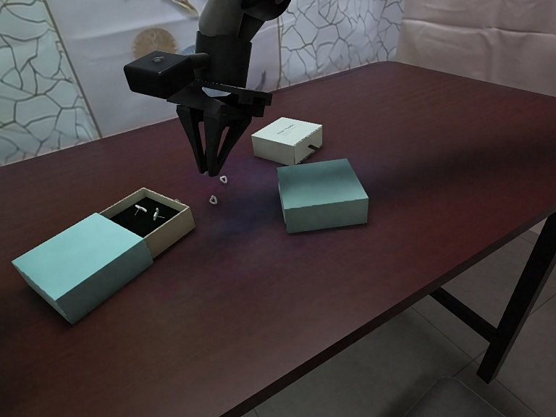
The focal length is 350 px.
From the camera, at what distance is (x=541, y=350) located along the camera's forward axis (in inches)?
39.69

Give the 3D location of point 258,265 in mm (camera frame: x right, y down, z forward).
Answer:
(-21, 59, 359)

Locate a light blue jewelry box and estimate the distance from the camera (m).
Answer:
(108, 256), 0.338 m

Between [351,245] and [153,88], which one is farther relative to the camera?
[351,245]

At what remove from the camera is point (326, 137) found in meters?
0.588

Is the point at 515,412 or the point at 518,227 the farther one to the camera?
the point at 515,412

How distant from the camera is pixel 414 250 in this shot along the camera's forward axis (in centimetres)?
35.4

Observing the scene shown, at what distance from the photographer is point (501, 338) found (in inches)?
33.32

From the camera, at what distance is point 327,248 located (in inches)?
14.52

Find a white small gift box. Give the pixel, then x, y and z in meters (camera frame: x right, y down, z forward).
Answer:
[286,142], at (0.012, -0.096, 0.505)

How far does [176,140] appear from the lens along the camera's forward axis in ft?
2.093

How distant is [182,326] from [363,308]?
16.0 centimetres

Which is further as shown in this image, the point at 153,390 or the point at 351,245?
the point at 351,245

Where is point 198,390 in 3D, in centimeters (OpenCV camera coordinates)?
(-5.9, 13.6, 25.9)

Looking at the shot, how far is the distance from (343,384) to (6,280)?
881 millimetres

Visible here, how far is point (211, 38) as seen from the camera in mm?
333

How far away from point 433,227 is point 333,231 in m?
0.108

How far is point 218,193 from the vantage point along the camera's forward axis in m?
0.477

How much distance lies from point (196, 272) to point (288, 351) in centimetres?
13.2
